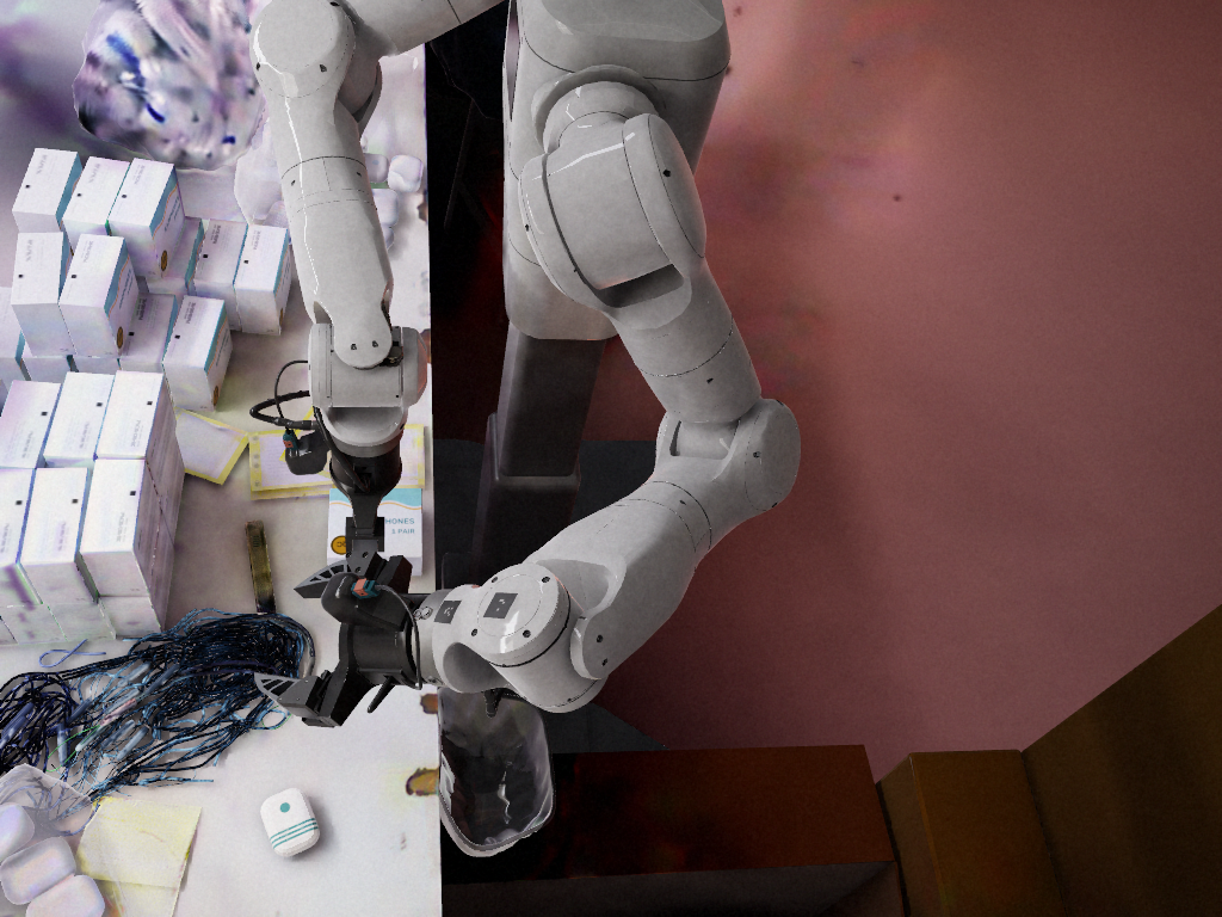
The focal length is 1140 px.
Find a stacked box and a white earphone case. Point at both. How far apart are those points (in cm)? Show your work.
Stacked box: pixel (133, 514), depth ≈ 108.2 cm
White earphone case: pixel (287, 826), depth ≈ 109.8 cm
Difference across the image ≈ 33.2 cm
Depth difference = 109.8 − 108.2 = 1.6 cm
Total distance = √(difference across the image² + depth difference²) = √(33.2² + 1.6²) = 33.2 cm
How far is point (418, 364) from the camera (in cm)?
103.8
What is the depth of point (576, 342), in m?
1.269
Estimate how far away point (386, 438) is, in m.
1.094
